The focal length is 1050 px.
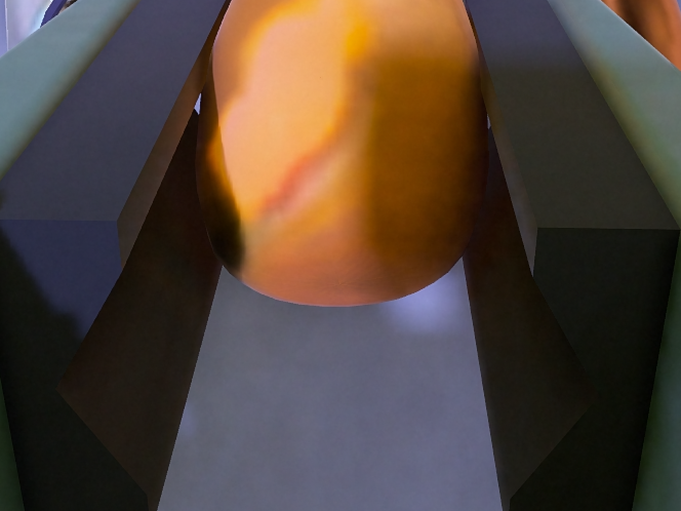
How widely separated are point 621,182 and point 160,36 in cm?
4.2

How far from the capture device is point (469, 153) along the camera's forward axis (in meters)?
0.080

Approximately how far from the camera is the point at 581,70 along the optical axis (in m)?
0.078

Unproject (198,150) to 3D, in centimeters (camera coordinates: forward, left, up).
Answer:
(8.4, 1.1, 0.8)

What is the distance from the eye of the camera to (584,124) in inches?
2.68

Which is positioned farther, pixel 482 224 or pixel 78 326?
pixel 482 224

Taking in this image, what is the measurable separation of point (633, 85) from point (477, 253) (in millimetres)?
22

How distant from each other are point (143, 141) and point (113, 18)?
1.05 inches

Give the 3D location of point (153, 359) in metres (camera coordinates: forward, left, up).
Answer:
(0.072, 0.013, -0.007)

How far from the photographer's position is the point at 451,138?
78 millimetres

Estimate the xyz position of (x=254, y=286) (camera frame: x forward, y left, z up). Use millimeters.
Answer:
(85, 7, -3)

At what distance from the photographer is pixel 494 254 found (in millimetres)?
86

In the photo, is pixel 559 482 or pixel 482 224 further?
pixel 482 224

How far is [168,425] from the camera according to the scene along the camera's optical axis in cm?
7.0

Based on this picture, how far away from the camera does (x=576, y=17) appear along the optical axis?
8.9 centimetres

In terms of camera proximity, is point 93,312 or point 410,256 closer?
point 93,312

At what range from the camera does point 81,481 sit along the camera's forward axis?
2.49 inches

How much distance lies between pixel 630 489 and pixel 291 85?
3.7 cm

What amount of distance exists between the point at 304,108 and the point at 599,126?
0.83 inches

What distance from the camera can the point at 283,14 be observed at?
0.079 meters
